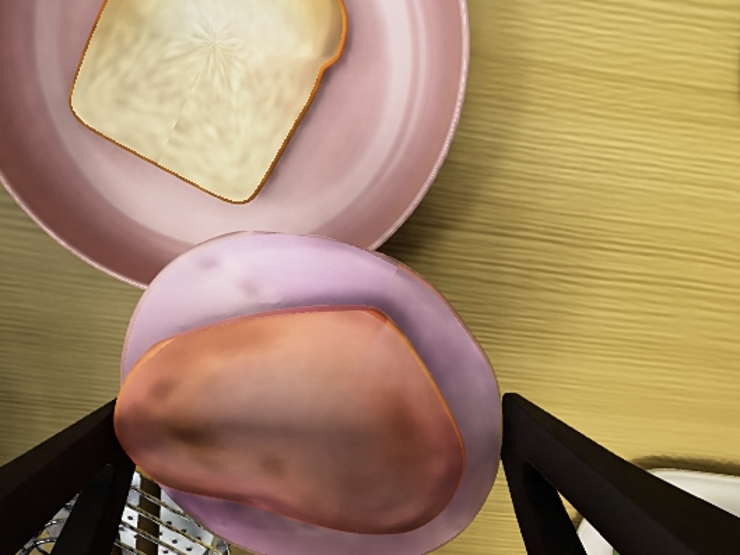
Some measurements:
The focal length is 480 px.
Say which is nearer to the lens: the surface at x=227, y=14 or the surface at x=379, y=104. the surface at x=227, y=14
The surface at x=137, y=457 is how far from the camera? 3.9 inches
Checking: how far is the surface at x=137, y=457 from the surface at x=354, y=229? 5.8 inches
Tell me the distance between the camera and the surface at x=220, y=510. 4.6 inches
Which one's nearer, the surface at x=484, y=489 or the surface at x=354, y=229? the surface at x=484, y=489
How much distance lies between the surface at x=220, y=510 and the surface at x=227, y=14, point to point? 6.9 inches
depth from camera for the surface at x=232, y=113 7.7 inches
